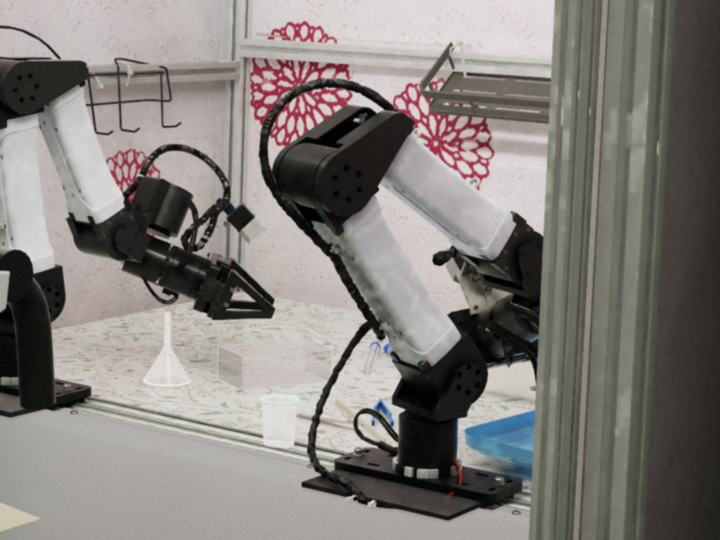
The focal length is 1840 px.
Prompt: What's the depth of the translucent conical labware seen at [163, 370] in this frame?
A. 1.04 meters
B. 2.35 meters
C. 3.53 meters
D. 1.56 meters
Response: B

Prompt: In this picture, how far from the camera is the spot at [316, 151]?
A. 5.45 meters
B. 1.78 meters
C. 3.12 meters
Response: B

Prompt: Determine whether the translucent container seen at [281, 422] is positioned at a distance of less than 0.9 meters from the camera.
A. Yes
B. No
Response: B

